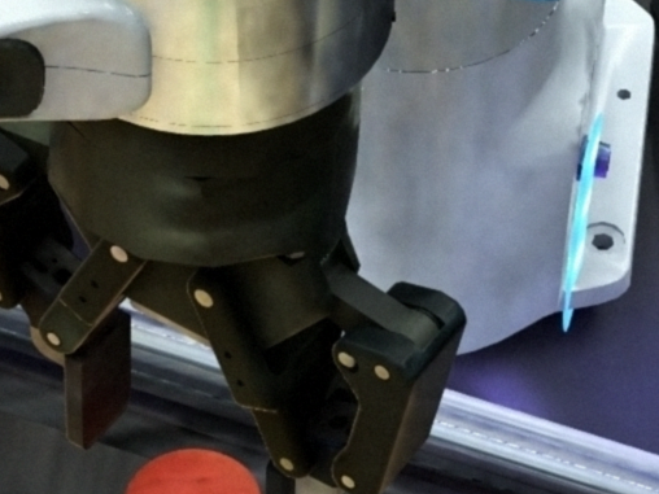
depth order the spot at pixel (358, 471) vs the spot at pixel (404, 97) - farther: the spot at pixel (404, 97)
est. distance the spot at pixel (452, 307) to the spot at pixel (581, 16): 46 centimeters
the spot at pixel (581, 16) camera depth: 129 centimeters
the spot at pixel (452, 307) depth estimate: 84 centimeters
